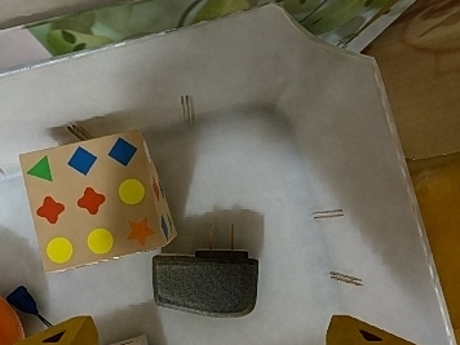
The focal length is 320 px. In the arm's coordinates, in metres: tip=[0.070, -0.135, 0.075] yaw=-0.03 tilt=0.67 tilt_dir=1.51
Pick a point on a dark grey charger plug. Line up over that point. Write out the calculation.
Dark grey charger plug: pixel (235, 296)
Going straight down, the gripper lands at: (207, 279)
Error right in the image ≈ 0.015 m
Error up in the image ≈ -0.009 m
Image right, in the arm's axes = (cos(yaw), sin(yaw)) = (cos(-0.03), sin(-0.03)) = (1.000, -0.030)
Image up, in the arm's axes = (-sin(yaw), cos(yaw)) = (0.030, 1.000)
Move = error right · image right + error up · image up = 0.015 · (1.000, -0.030) + (-0.009) · (0.030, 1.000) = (0.015, -0.009) m
Goal = tip + move = (0.070, -0.135) + (0.015, -0.009) = (0.085, -0.144) m
Distance to move = √(0.015² + (-0.009)²) = 0.017 m
Already lined up (within 0.02 m)? 0.017 < 0.02, so yes
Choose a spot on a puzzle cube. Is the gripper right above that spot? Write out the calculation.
Puzzle cube: pixel (71, 195)
Going straight down, the gripper lands at: (207, 279)
Error right in the image ≈ -0.062 m
Error up in the image ≈ 0.044 m
Image right, in the arm's axes = (cos(yaw), sin(yaw)) = (cos(-0.03), sin(-0.03)) = (1.000, -0.030)
Image up, in the arm's axes = (-sin(yaw), cos(yaw)) = (0.030, 1.000)
Move = error right · image right + error up · image up = -0.062 · (1.000, -0.030) + 0.044 · (0.030, 1.000) = (-0.061, 0.046) m
Goal = tip + move = (0.070, -0.135) + (-0.061, 0.046) = (0.009, -0.089) m
Distance to move = √((-0.061)² + 0.046²) = 0.076 m
Lined up (within 0.02 m)? 0.076 ≥ 0.02, so no
